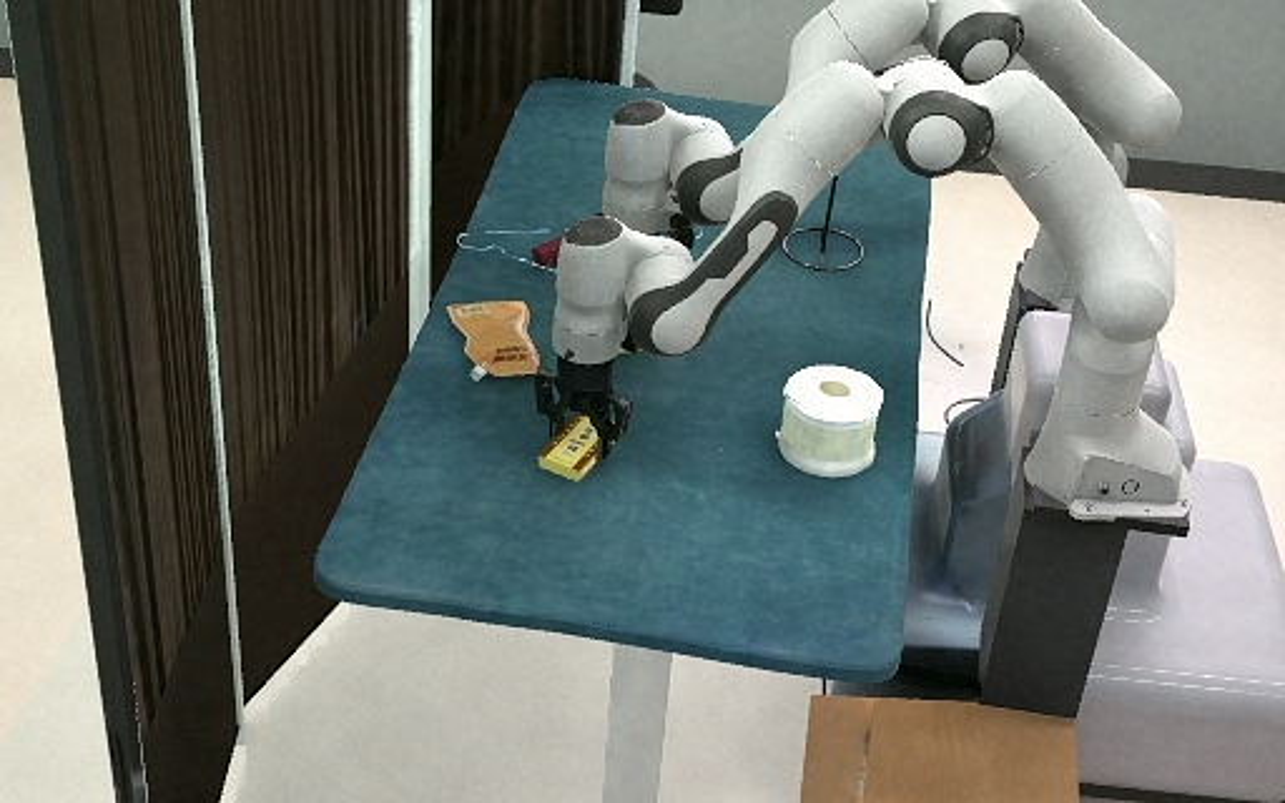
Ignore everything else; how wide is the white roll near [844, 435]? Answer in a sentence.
It measures about 0.12m.
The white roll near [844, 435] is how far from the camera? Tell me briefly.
Looks like 2.53m.
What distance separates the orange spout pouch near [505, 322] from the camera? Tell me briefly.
Somewhere near 2.77m.
